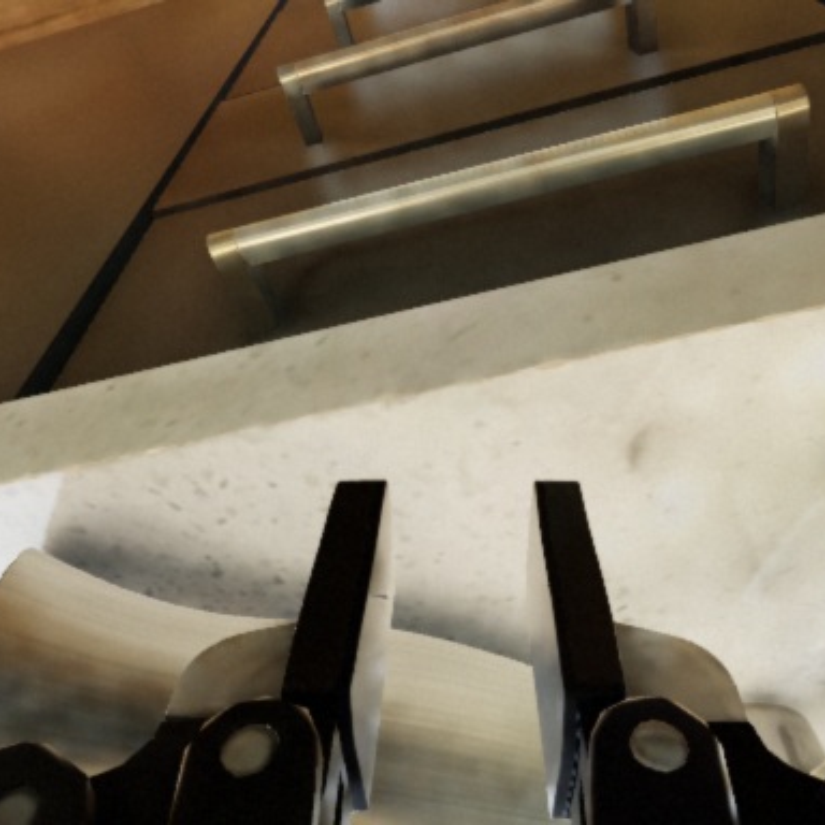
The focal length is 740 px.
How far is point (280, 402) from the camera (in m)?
0.17
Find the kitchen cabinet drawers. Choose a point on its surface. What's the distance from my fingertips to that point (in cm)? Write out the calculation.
Where the fingertips would meet: at (461, 533), depth: about 10.9 cm
Kitchen cabinet drawers: at (510, 50), depth: about 38.5 cm
Ahead = object depth - fingertip depth = 38.5 - 10.9 = 27.6 cm
Right of the fingertips: about 2.4 cm
Down from the fingertips: about -20.7 cm
Total distance = sqrt(ahead^2 + right^2 + down^2) = sqrt(27.6^2 + 2.4^2 + (-20.7)^2) = 34.6 cm
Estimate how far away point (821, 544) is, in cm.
20.2
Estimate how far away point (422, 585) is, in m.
0.21
